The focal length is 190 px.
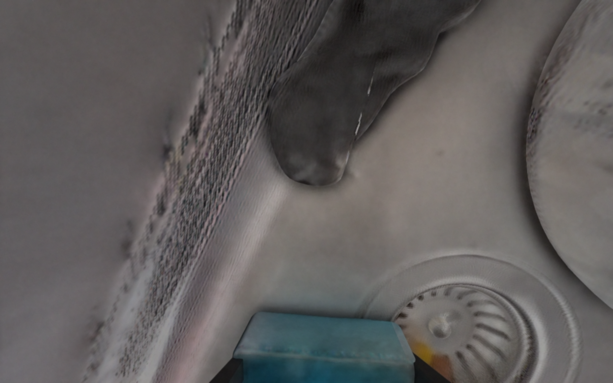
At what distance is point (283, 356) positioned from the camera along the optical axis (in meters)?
0.082

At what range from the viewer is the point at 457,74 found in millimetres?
88

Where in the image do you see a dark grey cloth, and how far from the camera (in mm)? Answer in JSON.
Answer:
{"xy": [350, 35], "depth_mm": 78}

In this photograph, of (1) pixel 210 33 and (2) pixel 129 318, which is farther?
(2) pixel 129 318

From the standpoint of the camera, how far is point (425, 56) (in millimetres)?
79

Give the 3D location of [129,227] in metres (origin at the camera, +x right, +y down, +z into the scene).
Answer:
(-0.066, 0.013, 0.071)

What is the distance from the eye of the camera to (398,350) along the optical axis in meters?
0.084

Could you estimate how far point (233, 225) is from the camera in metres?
0.100

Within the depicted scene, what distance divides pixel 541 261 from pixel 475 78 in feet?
0.315

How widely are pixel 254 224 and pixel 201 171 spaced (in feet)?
0.122

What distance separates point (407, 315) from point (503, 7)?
0.552 feet

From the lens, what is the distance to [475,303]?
118mm

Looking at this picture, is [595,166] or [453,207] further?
[453,207]

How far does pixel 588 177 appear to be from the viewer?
0.064m

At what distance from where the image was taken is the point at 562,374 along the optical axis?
0.102 meters

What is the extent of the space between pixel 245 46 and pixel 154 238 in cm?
8.7

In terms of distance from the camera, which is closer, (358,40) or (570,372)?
(358,40)

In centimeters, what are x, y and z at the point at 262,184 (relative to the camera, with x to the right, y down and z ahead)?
(-2.3, -0.4, 9.8)
